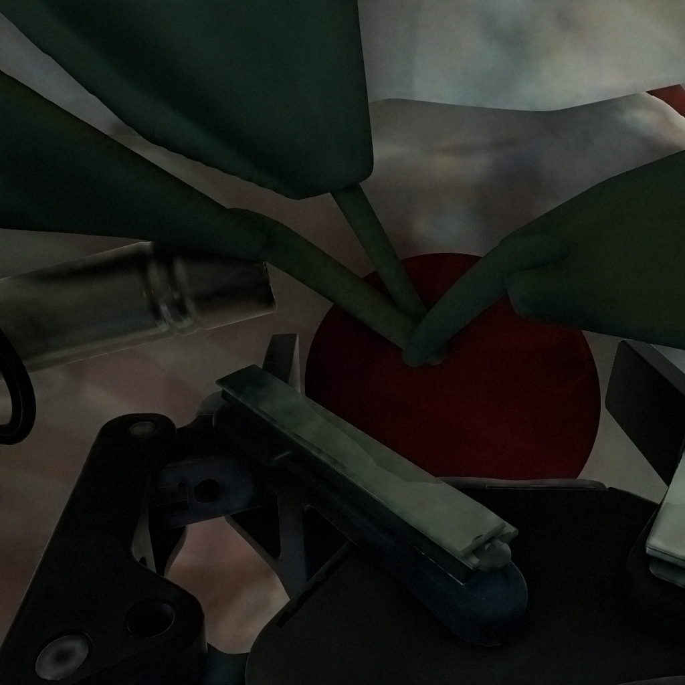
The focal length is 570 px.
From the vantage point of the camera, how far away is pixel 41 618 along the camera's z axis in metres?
0.07

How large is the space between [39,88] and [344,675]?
0.398 ft

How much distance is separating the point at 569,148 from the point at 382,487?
0.11 metres

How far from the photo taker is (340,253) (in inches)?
6.60

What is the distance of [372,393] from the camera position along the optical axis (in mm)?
132

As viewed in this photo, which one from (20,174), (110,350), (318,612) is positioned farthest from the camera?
(110,350)

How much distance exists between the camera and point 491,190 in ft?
0.54

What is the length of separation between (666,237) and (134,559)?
107 mm

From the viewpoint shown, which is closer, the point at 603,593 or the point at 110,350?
the point at 603,593

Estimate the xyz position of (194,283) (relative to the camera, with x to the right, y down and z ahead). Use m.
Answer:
(-0.036, -0.014, 0.138)

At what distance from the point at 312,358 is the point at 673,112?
0.341 feet

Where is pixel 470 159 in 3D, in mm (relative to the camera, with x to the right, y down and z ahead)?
(35, -50, 157)

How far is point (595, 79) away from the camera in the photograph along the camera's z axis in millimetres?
101

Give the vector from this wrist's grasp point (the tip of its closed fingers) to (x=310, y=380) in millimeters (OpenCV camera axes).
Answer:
(-40, 8, -22)

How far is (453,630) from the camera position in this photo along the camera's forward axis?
71 mm

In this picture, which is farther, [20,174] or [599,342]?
[599,342]

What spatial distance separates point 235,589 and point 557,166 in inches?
6.57

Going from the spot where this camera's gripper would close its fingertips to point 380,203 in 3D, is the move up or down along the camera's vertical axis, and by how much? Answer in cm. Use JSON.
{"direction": "up", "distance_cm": 4.1}

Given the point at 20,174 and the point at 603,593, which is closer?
the point at 603,593

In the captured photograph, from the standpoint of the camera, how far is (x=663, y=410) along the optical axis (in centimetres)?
13.3

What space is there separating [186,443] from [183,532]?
0.73 inches

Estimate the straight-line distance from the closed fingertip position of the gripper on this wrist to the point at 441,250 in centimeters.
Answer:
2.9

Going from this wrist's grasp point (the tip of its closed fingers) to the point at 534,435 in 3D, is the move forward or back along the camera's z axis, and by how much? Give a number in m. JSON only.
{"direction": "back", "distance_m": 0.048}

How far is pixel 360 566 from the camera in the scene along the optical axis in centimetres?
8.3

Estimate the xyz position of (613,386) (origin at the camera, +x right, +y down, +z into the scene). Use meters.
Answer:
(0.074, 0.012, 0.157)

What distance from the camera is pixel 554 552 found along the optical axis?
8.4 cm

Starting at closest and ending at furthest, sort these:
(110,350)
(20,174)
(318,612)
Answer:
(318,612), (20,174), (110,350)
